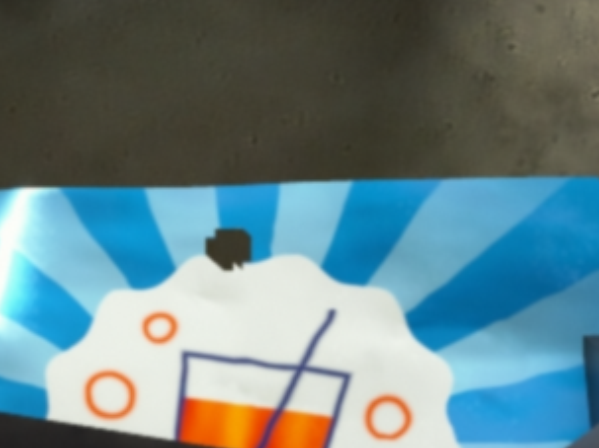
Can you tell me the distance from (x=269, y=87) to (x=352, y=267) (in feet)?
0.663

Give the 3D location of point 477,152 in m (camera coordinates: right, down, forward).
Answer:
(0.041, -0.017, 0.345)

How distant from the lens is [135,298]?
0.150 m

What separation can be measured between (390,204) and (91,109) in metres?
0.207

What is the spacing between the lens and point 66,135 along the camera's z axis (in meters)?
0.344

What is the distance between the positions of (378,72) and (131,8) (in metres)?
0.061

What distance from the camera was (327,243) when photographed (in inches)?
5.86

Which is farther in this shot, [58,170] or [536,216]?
[58,170]

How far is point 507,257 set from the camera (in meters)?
0.148

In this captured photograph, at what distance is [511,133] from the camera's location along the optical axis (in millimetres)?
346

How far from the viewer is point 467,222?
0.148 metres

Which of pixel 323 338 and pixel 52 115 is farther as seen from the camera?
pixel 52 115

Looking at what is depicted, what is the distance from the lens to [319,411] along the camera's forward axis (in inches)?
5.82

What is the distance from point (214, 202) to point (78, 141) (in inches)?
7.80

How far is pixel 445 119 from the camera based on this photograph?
346mm

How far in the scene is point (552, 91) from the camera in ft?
1.141

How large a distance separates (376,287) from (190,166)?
198mm

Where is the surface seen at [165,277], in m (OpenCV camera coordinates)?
(-0.014, 0.005, 0.151)

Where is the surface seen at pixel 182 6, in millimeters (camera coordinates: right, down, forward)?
(-28, -52, 351)
